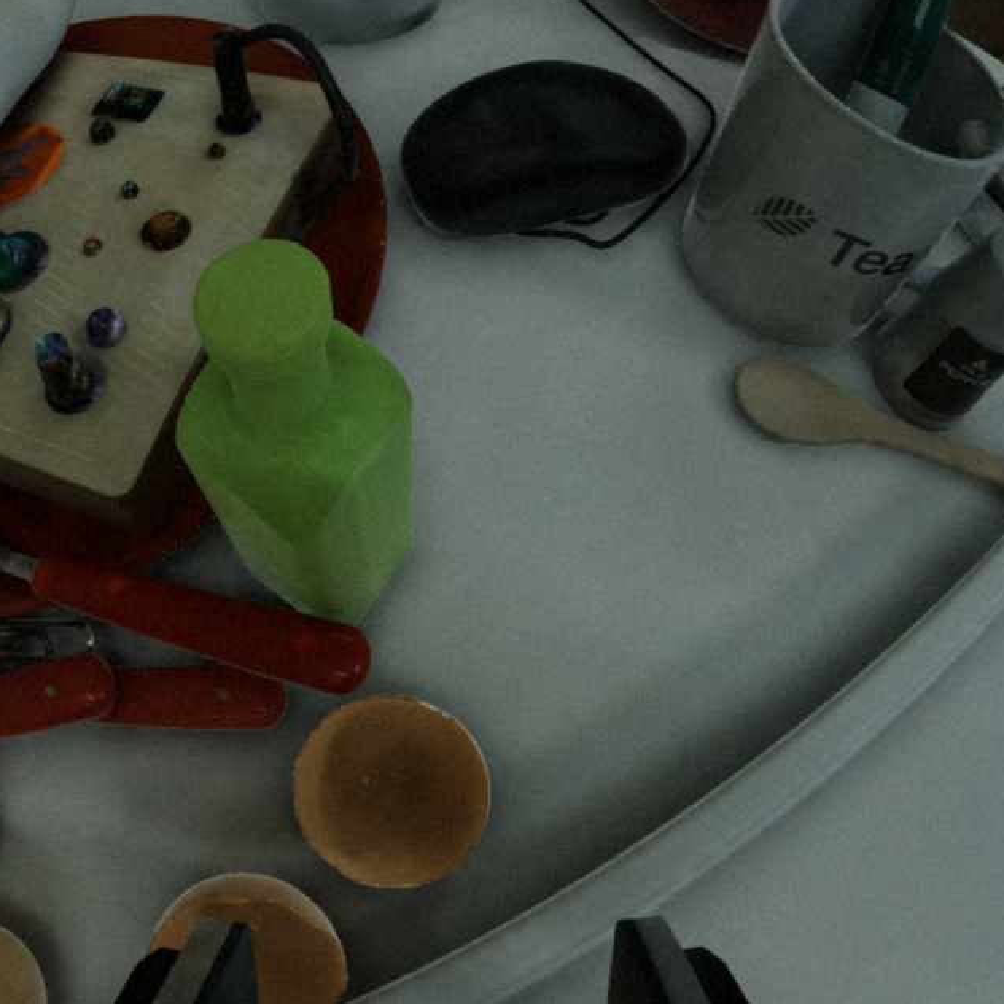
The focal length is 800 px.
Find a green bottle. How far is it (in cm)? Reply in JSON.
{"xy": [304, 521], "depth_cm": 13.8}
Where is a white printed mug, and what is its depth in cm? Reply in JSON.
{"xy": [774, 194], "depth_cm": 21.1}
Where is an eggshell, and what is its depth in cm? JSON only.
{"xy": [381, 789], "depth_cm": 18.9}
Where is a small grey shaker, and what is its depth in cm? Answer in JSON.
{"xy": [1001, 274], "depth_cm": 18.8}
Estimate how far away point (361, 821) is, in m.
0.180
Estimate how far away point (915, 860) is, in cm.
17.2
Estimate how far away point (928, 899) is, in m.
0.166
